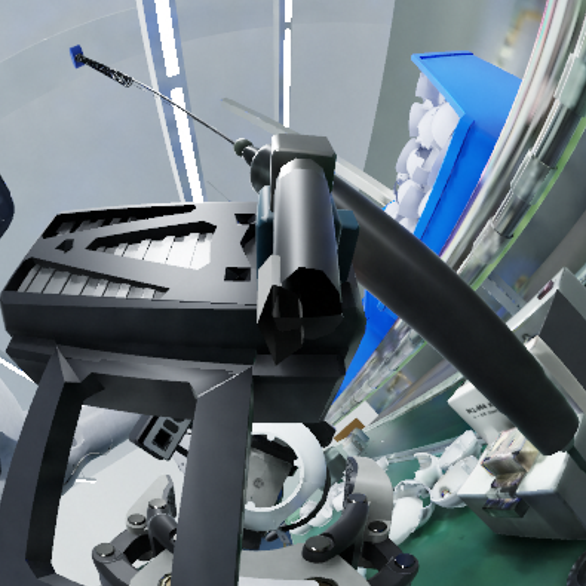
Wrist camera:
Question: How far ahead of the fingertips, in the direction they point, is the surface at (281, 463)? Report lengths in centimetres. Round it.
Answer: Around 7 cm to go.

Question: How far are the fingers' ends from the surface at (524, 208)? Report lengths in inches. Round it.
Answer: Distance is 12 in.

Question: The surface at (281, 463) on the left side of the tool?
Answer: No

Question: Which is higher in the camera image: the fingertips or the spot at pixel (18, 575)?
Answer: The fingertips are higher in the camera image.

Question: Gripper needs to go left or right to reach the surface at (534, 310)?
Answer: Right for the surface at (534, 310).

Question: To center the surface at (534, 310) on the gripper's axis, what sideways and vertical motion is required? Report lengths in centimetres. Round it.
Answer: Go 23 cm to the right and 10 cm up.

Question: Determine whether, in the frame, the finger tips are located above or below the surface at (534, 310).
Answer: The finger tips appear below the surface at (534, 310) in the frame.

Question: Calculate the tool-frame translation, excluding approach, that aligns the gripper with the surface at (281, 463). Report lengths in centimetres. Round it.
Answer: The sideways and vertical offset from the gripper's axis to the surface at (281, 463) is 1 cm to the right and 2 cm down.

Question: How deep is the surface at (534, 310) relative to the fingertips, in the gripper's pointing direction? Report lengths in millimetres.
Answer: Roughly 35 mm ahead of the tips.

